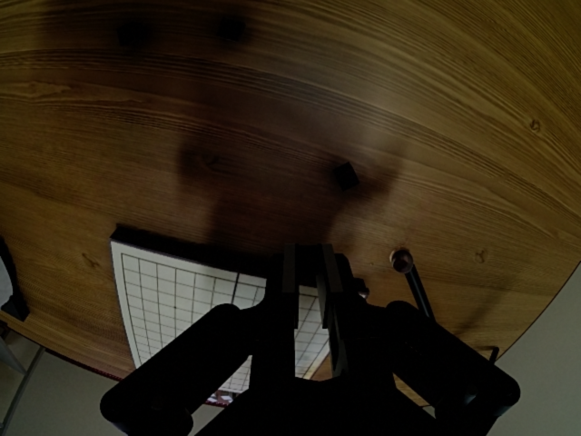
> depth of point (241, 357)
about 96 millimetres
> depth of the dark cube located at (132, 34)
about 108 millimetres
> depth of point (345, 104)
about 144 millimetres
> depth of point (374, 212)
about 178 millimetres
